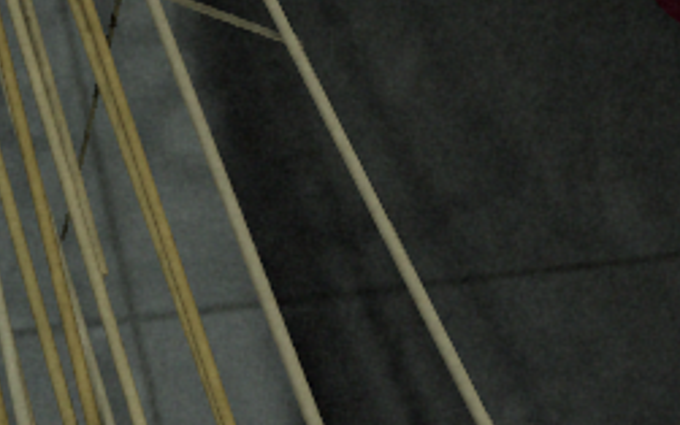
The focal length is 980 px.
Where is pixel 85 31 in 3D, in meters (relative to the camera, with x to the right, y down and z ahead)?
(-0.063, -0.045, 0.244)

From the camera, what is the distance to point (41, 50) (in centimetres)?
24.0

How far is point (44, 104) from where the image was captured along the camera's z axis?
0.751ft

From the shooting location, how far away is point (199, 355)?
0.211 metres

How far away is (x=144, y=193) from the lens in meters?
0.226

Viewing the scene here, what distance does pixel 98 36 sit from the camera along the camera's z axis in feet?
0.789

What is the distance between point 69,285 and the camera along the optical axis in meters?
0.214

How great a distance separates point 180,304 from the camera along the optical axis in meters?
0.218

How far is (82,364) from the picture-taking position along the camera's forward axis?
0.668 ft

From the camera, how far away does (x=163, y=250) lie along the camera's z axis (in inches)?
8.68

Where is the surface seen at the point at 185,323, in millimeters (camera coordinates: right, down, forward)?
(-35, 25, 216)
